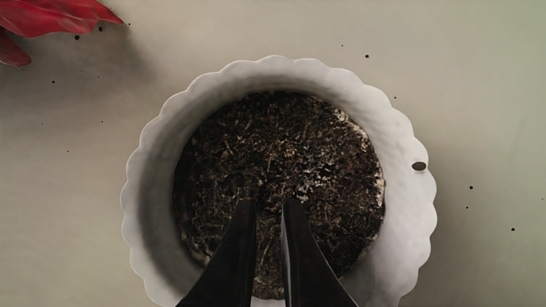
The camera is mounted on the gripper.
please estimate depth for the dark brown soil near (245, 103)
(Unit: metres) 0.178 m
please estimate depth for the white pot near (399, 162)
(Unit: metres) 0.161 m
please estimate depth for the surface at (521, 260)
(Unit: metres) 0.252 m
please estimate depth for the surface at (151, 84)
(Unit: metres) 0.229 m
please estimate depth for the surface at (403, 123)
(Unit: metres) 0.149 m
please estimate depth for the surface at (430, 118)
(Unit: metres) 0.235 m
